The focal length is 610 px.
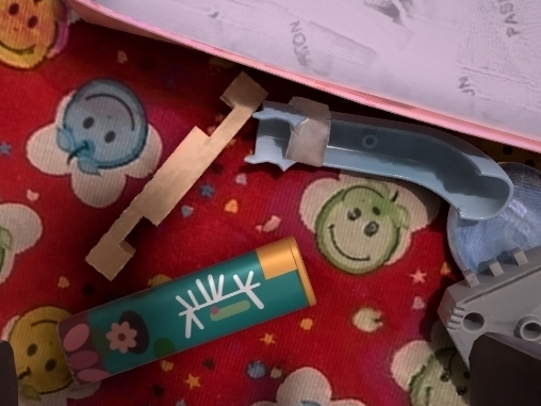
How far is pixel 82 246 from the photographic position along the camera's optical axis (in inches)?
7.67

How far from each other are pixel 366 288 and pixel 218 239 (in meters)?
0.051

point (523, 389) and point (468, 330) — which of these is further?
point (468, 330)

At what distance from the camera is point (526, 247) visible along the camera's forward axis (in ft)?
0.636

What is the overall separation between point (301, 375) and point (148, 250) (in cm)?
6.6

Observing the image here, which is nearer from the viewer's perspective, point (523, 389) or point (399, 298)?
point (523, 389)

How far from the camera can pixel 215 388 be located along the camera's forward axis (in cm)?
20.1

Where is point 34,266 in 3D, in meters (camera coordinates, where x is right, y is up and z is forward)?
(-0.077, -0.021, 0.195)

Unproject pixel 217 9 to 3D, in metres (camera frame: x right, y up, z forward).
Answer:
(-0.016, 0.061, 0.188)

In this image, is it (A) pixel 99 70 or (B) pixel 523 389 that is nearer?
(B) pixel 523 389

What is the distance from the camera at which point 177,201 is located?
0.185m

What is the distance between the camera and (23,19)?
18.6 cm

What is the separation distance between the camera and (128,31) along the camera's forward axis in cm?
18.4

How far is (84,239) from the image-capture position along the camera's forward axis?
0.639ft

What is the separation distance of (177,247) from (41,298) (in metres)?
0.048

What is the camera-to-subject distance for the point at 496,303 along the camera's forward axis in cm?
18.3

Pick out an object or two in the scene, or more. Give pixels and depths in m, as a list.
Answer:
- teal lighter (285, 280): 0.189 m

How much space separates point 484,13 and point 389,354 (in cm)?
11.3
